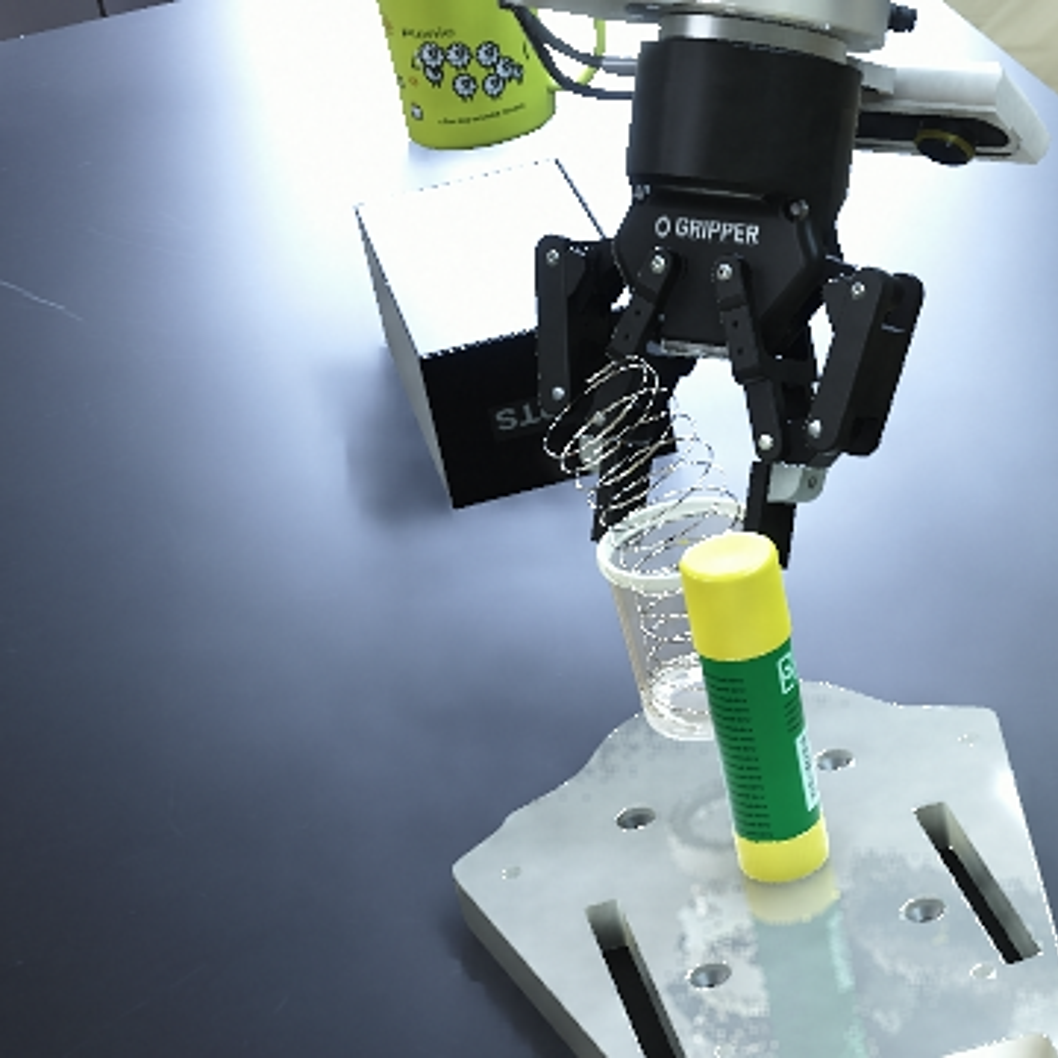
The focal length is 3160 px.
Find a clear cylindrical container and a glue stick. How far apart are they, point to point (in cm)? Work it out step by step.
Clear cylindrical container: pixel (653, 536), depth ≈ 107.8 cm
Glue stick: pixel (759, 797), depth ≈ 100.6 cm
Offset in the image plane ≈ 9.2 cm
Depth offset = 107.8 - 100.6 = 7.2 cm
Distance = sqrt(offset in the image plane^2 + depth offset^2) = sqrt(9.2^2 + 7.2^2) = 11.7 cm
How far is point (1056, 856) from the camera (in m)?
1.048
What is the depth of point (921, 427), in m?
1.349
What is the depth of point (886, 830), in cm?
104.1
